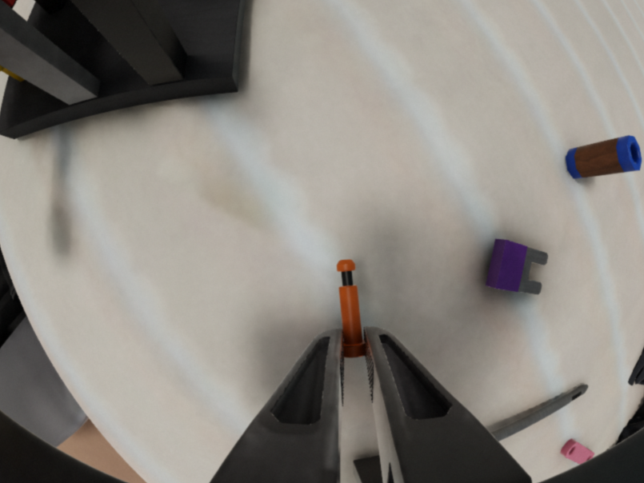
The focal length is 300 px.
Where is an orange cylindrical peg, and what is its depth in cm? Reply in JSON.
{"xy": [354, 332], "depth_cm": 9.0}
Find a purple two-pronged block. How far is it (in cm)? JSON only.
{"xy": [520, 256], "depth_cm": 13.3}
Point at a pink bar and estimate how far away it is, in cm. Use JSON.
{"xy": [569, 453], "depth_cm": 15.9}
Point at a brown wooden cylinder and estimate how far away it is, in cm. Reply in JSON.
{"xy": [619, 161], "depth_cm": 10.9}
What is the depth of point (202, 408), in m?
0.120
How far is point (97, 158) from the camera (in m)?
0.107
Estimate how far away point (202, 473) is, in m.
0.120
